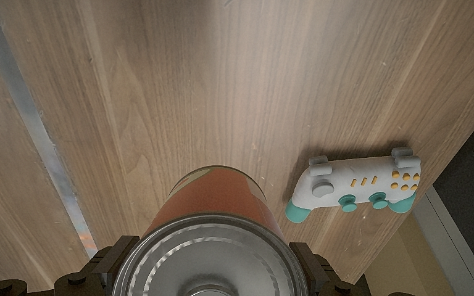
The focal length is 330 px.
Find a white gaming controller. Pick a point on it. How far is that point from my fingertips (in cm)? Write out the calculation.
Where the fingertips would meet: at (214, 260), depth ~ 14.6 cm
White gaming controller: at (348, 184), depth ~ 36.0 cm
Forward = object depth - fingertip depth = 36.0 - 14.6 = 21.4 cm
Right of the fingertips ~ 13.1 cm
Down from the fingertips ~ -1.0 cm
Distance = sqrt(forward**2 + right**2 + down**2) = sqrt(21.4**2 + 13.1**2 + (-1.0)**2) = 25.1 cm
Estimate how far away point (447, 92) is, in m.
0.331
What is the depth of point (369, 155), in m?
0.390
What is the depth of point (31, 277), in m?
0.571
